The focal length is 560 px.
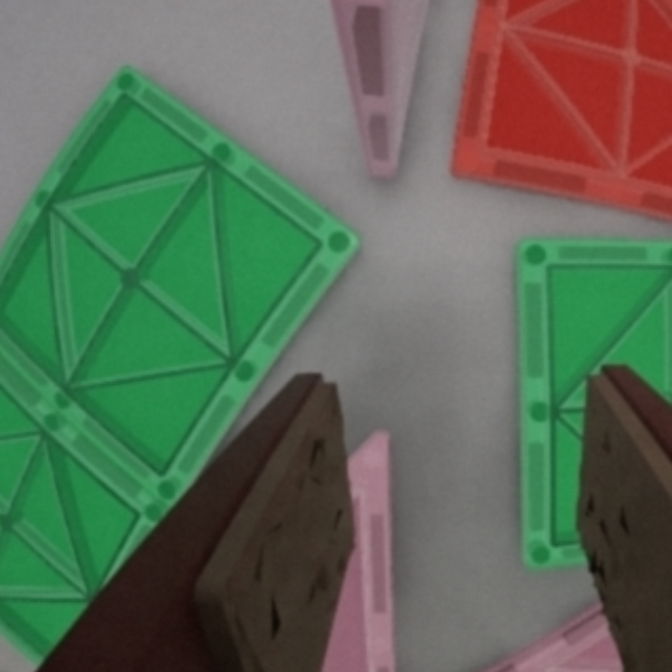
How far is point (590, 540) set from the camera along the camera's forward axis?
0.057 metres

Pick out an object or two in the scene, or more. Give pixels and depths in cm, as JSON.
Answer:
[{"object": "red square tile", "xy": [645, 97], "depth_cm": 10.6}, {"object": "green square", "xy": [154, 209], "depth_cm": 12.0}]

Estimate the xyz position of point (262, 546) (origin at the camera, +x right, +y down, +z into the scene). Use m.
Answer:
(-0.006, 0.015, 0.039)

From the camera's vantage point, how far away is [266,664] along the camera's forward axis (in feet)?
0.115

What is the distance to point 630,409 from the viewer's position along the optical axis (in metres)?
0.049

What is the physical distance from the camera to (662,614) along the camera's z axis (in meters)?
0.033

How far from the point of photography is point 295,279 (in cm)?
11.7

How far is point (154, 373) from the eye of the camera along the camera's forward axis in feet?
0.398

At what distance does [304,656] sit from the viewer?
0.144 ft

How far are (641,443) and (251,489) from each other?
3.3 centimetres

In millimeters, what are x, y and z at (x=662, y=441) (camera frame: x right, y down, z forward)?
(27, 9, 41)

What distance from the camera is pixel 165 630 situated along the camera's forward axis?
28 mm
